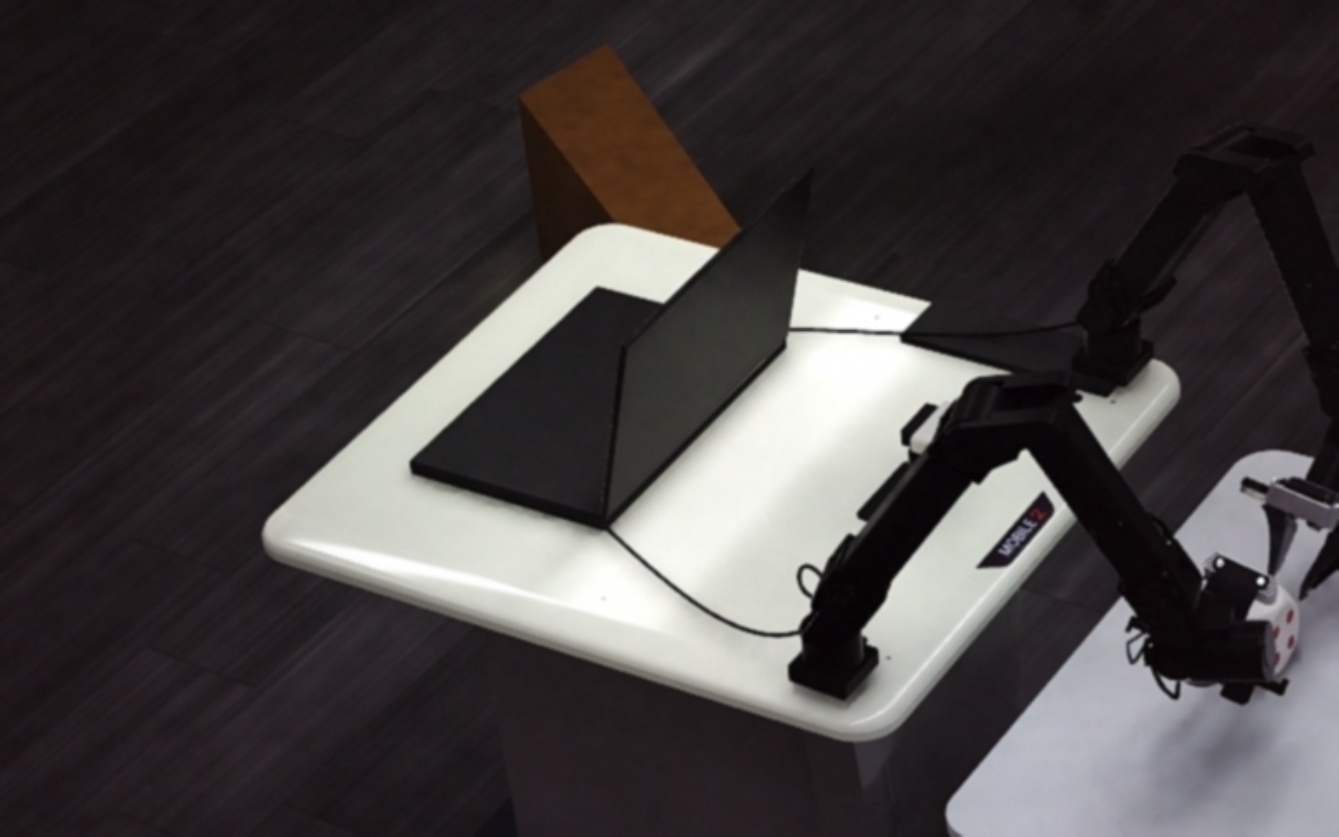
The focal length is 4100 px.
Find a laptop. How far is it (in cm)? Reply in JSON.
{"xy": [618, 398], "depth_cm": 425.6}
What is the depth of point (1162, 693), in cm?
420.3
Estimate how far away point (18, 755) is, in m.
5.39
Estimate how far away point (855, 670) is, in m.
4.10
